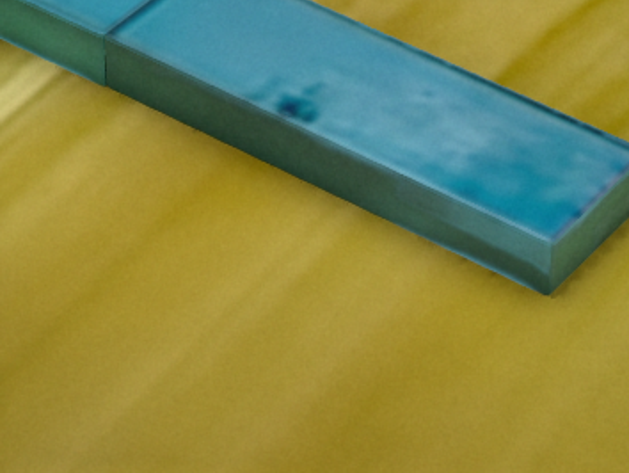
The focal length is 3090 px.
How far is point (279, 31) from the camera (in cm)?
50.9
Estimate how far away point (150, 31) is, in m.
0.508
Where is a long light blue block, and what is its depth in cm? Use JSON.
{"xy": [235, 61], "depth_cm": 50.2}
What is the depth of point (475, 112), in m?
0.494
